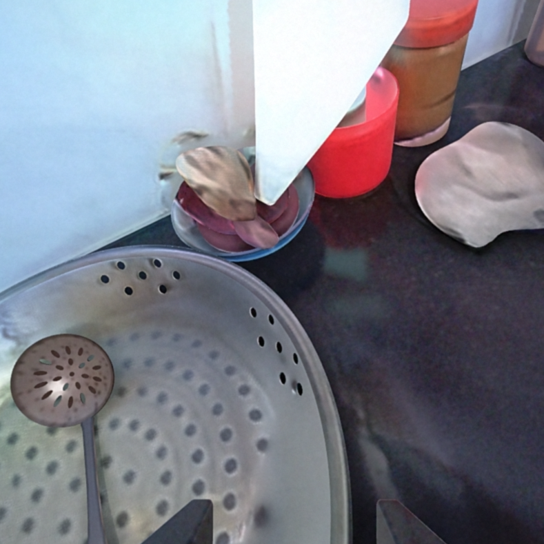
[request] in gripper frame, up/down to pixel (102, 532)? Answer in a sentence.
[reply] Nudge it 9.7 cm down.
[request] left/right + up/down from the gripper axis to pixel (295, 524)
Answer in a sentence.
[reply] Move the gripper 0.1 cm left and 8.2 cm down.
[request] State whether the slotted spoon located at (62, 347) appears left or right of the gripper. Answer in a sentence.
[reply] The answer is left.
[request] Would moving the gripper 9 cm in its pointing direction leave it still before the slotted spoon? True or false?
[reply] True.
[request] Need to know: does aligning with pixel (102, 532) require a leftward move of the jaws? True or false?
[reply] True.
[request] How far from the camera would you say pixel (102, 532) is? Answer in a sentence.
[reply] It's roughly 19.1 cm from the lens.
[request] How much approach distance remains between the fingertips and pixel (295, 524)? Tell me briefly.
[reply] About 10.8 cm, forward only.
